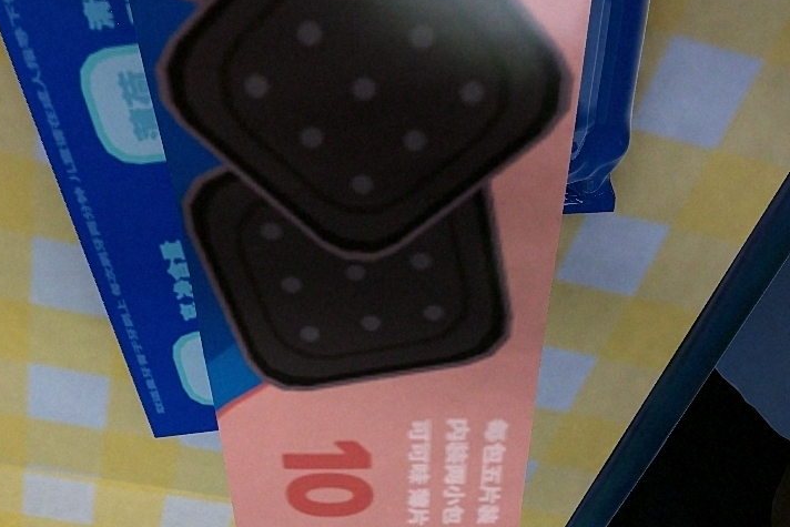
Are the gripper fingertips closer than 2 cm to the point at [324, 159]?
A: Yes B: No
B
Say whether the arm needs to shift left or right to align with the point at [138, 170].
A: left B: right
A
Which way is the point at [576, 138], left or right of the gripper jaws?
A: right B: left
A
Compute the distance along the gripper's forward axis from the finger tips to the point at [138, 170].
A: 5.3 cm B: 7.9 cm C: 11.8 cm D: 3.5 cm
C
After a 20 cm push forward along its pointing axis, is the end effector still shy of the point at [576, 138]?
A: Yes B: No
B
